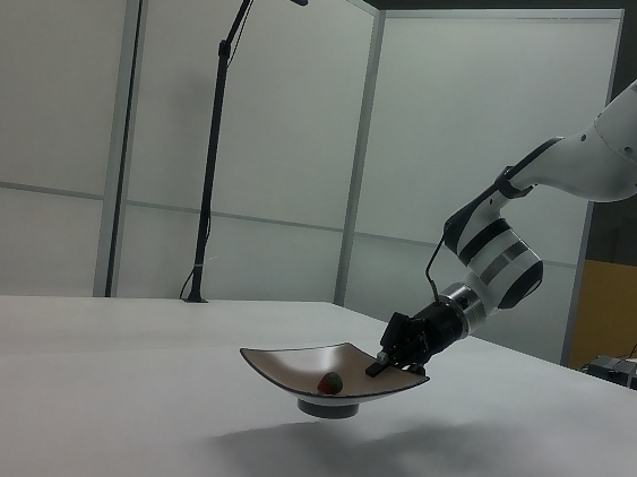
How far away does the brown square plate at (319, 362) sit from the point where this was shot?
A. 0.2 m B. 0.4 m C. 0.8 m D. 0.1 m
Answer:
C
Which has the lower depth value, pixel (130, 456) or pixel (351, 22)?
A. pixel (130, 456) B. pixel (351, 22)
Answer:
A
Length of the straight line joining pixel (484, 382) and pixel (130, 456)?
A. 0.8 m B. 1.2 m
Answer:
A
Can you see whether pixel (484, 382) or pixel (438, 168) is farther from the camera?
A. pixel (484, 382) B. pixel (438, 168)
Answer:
B
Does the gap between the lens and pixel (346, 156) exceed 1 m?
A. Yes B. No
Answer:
A
